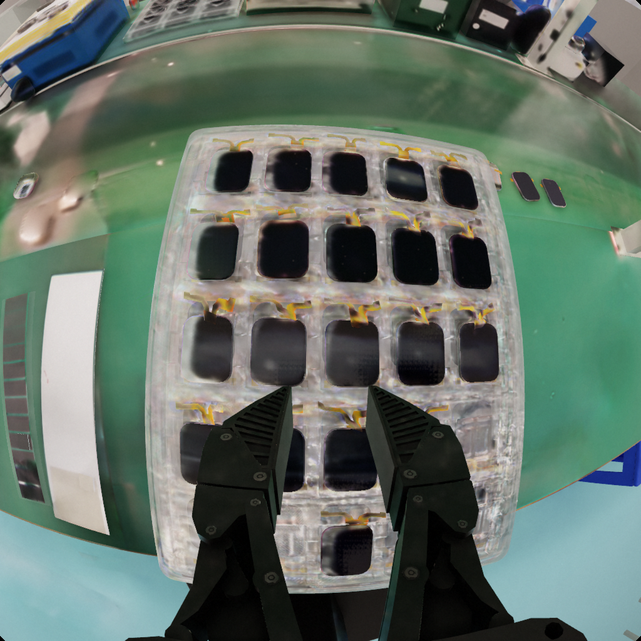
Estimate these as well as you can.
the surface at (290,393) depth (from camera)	15.3 centimetres
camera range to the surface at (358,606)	54.4 centimetres
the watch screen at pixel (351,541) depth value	17.7 centimetres
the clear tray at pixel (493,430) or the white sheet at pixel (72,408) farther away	the white sheet
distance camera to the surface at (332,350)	20.1 centimetres
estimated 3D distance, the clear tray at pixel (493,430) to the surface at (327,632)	52.2 centimetres
